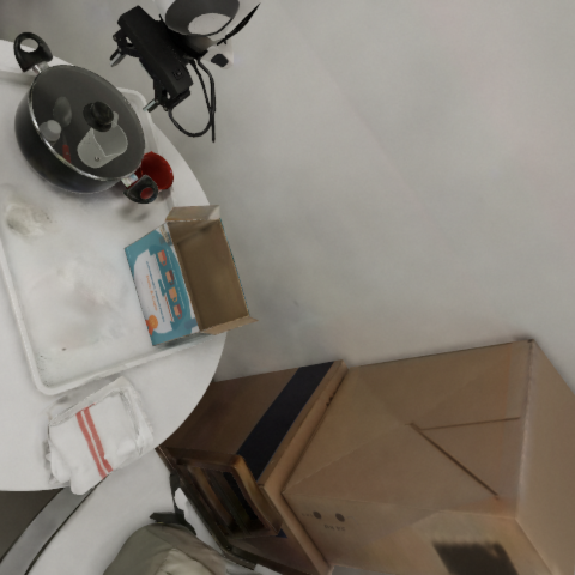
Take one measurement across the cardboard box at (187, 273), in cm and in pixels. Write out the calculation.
Actual size ≈ 22.7 cm
Edge pixels: (136, 290), (233, 258)
Size in the image = √((233 - 136)² + (290 - 258)²) = 102 px
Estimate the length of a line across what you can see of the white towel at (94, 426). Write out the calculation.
Actual size ≈ 14.7 cm
Edge pixels: (80, 401), (118, 465)
Size in the image = √((118 - 80)² + (465 - 401)²) = 74 px
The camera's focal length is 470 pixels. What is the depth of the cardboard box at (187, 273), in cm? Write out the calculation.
Depth = focal length · actual size / size in the image = 470 · 22.7 / 102 = 104.6 cm
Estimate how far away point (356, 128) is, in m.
1.184
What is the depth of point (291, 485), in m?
1.186
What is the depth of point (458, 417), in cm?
109.9
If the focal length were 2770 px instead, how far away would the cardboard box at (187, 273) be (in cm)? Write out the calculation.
Depth = focal length · actual size / size in the image = 2770 · 22.7 / 102 = 616.5 cm
